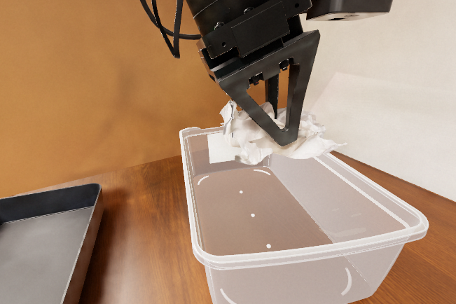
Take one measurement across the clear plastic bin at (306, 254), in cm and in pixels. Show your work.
True size ≈ 18.9 cm
Edges: (189, 227), (406, 202)
Size in the image = √((406 - 189)² + (227 - 202)²) = 218 px
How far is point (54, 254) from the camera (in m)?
0.31
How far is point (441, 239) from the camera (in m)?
0.29
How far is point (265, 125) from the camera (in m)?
0.18
